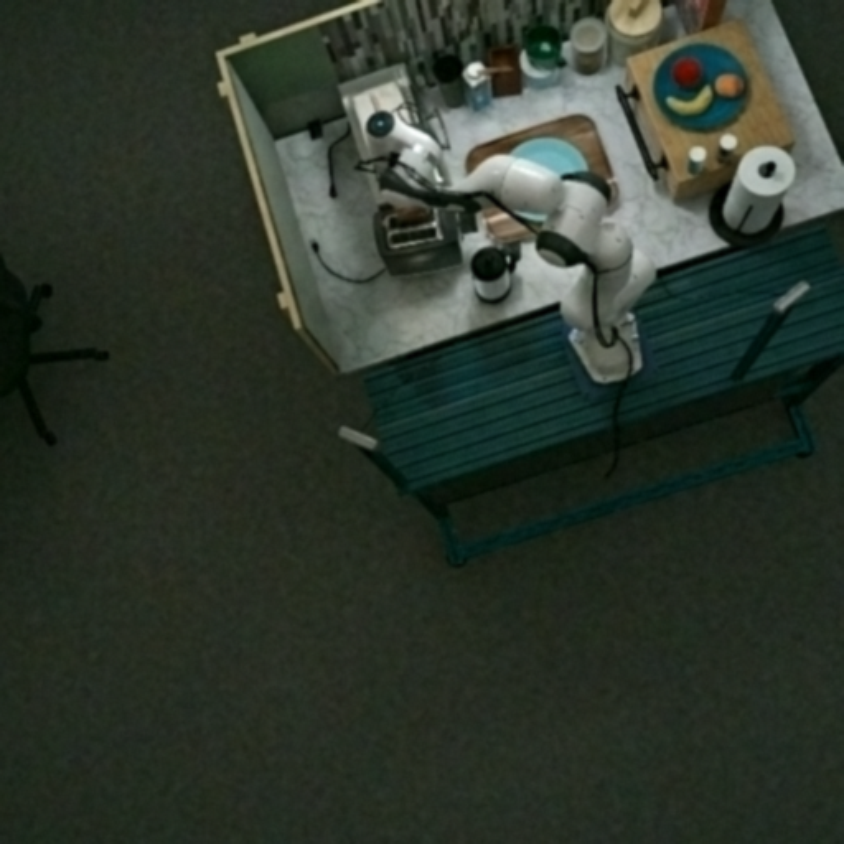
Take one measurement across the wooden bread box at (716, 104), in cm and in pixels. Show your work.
Real size: about 38.1 cm
Edge pixels: (634, 137), (769, 83)
Size in pixels = sqrt((769 - 634)^2 + (137 - 83)^2) = 145 px
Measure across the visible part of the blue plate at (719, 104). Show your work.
Real size: about 24.8 cm
Edge pixels: (699, 42), (699, 128)
Size in pixels = 128 - 42 = 86 px
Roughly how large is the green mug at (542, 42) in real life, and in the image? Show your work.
Real size: about 13.0 cm
Edge pixels: (539, 24), (548, 70)
Size in pixels = sqrt((548 - 539)^2 + (70 - 24)^2) = 47 px
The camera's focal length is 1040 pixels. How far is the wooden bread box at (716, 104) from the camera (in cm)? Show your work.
Distance = focal length * real size / size in pixels = 1040 * 38.1 / 145 = 273.3 cm
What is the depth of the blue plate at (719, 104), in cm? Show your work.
Distance = focal length * real size / size in pixels = 1040 * 24.8 / 86 = 299.9 cm
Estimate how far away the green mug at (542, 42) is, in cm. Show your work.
Distance = focal length * real size / size in pixels = 1040 * 13.0 / 47 = 287.7 cm
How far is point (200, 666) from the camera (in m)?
3.709
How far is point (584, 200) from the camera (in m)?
2.216
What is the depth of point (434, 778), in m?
3.531
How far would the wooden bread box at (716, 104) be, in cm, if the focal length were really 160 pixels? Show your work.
Distance = focal length * real size / size in pixels = 160 * 38.1 / 145 = 42.0 cm
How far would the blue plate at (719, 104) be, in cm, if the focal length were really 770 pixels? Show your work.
Distance = focal length * real size / size in pixels = 770 * 24.8 / 86 = 222.0 cm
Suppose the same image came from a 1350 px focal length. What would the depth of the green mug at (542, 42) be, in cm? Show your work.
Distance = focal length * real size / size in pixels = 1350 * 13.0 / 47 = 373.4 cm
